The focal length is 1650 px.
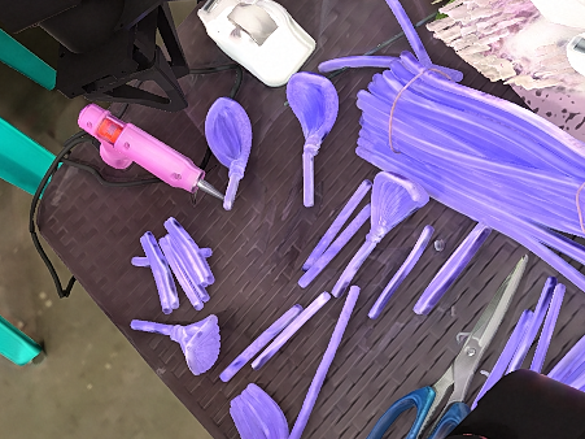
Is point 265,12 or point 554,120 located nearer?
point 554,120

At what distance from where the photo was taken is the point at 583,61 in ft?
3.518

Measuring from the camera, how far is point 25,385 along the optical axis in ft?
7.902

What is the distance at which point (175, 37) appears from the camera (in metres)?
1.223

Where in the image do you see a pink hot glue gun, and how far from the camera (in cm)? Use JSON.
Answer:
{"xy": [123, 138], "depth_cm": 125.0}

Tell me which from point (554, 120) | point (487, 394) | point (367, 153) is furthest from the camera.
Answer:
point (367, 153)

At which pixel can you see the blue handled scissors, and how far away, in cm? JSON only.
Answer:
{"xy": [462, 373], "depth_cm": 104.7}

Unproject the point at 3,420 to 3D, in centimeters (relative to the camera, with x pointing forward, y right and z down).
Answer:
(240.1, -41.8, 28.9)

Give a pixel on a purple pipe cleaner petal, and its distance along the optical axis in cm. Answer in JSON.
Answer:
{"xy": [249, 408], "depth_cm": 114.0}

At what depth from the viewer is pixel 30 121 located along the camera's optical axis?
2.705 m

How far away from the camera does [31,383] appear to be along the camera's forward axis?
2402mm

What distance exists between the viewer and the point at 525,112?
1073 millimetres

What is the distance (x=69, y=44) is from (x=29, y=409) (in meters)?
1.297

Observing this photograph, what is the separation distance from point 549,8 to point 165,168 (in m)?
0.316

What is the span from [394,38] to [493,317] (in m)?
0.272

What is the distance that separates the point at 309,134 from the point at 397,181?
0.144 meters

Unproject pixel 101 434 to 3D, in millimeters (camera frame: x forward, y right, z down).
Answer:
(2269, -261, 293)

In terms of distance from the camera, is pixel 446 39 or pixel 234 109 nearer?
pixel 446 39

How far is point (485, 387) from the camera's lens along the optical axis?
1.033 metres

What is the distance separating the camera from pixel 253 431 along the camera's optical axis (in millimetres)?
1128
